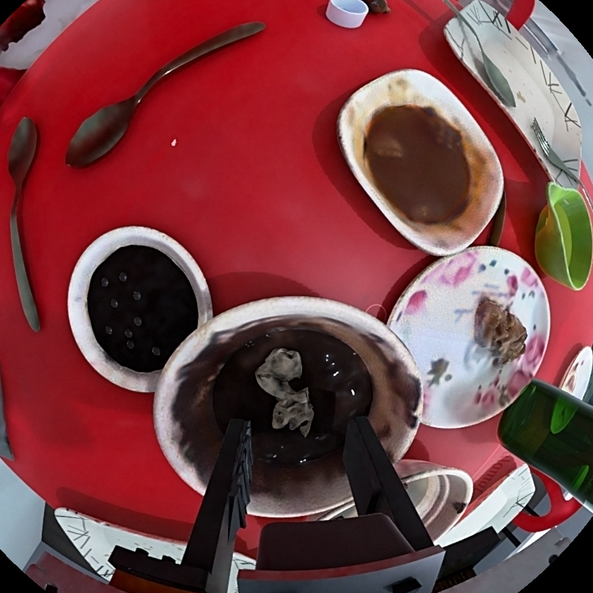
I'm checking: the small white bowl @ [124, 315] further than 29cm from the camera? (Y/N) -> N
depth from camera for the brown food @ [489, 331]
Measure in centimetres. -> 16.3
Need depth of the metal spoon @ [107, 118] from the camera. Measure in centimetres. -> 11.0
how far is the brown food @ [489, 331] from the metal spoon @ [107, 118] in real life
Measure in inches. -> 12.0
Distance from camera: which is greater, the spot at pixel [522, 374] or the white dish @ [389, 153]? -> spot at pixel [522, 374]
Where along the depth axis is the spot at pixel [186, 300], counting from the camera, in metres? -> 0.131
